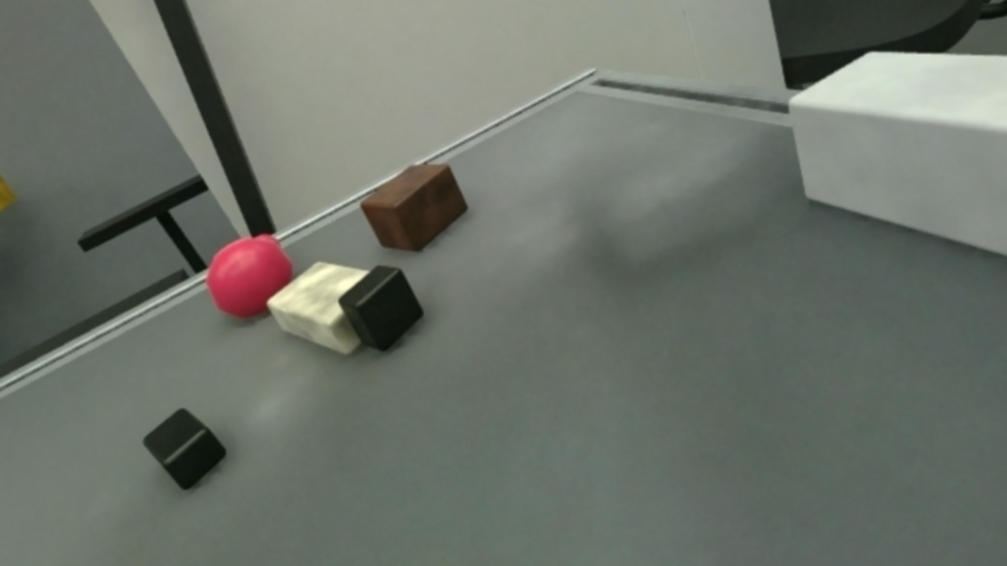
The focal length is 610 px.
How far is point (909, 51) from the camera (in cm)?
101.8
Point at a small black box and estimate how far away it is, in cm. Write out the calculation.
Pixel: (386, 294)
Edges: (354, 331), (409, 284)
Apparent size = sqrt((409 - 354)**2 + (331 - 284)**2) = 72 px
Real size ~ 3.4 cm
Depth = focal length * real size / apparent size = 610 * 3.4 / 72 = 28.8 cm
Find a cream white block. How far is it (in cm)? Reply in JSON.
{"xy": [323, 288], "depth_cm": 32.1}
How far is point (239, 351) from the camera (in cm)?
34.8
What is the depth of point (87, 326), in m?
0.710
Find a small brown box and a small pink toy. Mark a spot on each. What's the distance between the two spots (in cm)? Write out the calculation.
Small brown box: at (422, 211), depth ~ 36.5 cm
Small pink toy: at (248, 261), depth ~ 36.9 cm
Difference across the image ~ 11.0 cm
Depth difference = 36.9 - 36.5 = 0.4 cm
Distance = sqrt(difference across the image**2 + depth difference**2) = sqrt(11.0**2 + 0.4**2) = 11.0 cm
